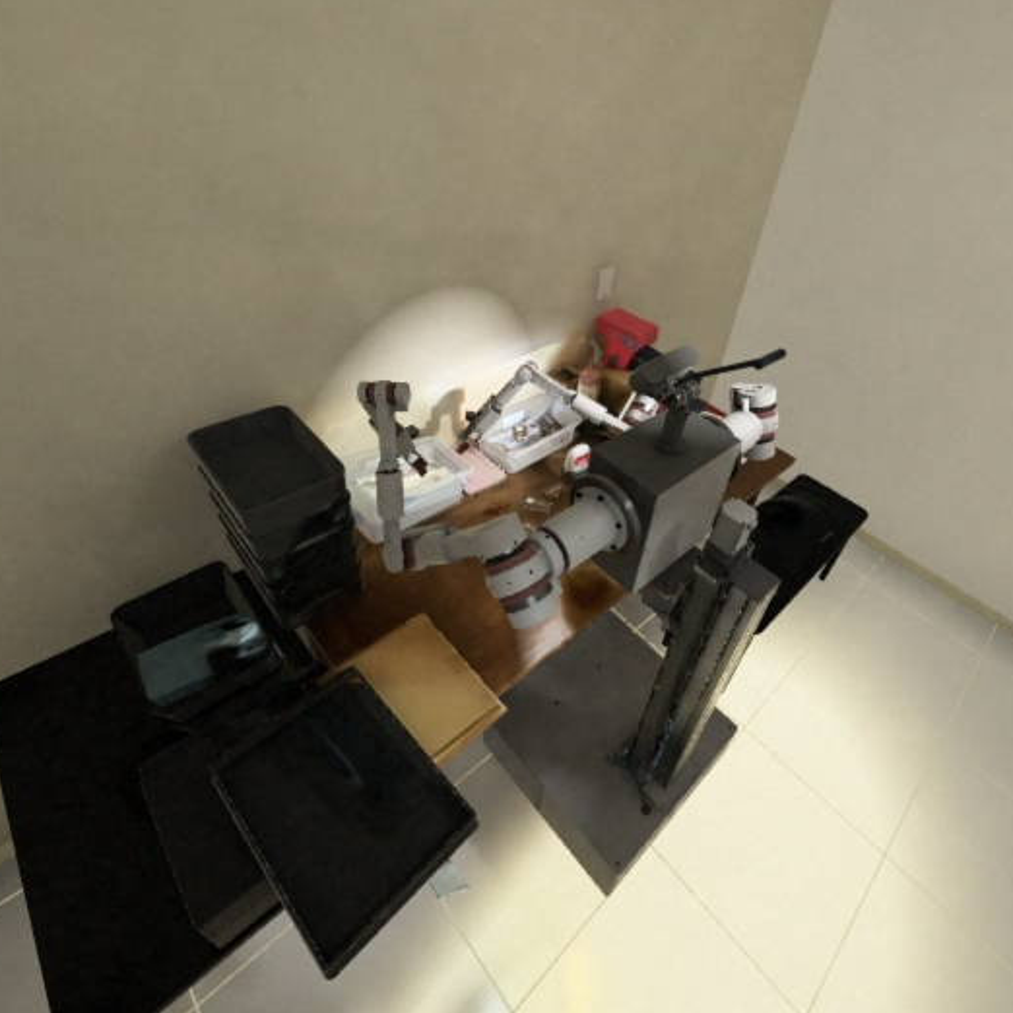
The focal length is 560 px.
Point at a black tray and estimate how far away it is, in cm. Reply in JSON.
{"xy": [295, 781], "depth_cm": 110.0}
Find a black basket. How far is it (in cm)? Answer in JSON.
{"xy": [202, 608], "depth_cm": 143.1}
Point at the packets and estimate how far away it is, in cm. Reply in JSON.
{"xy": [222, 643], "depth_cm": 127.2}
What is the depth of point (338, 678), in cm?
122.7
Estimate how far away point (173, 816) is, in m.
1.03
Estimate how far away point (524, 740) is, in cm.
162.4
